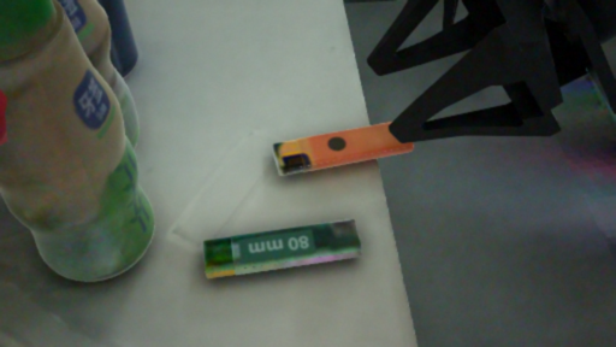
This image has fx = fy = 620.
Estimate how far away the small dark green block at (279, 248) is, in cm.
31.2
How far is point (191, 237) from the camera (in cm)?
33.0
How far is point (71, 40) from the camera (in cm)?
22.7
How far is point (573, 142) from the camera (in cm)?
45.1
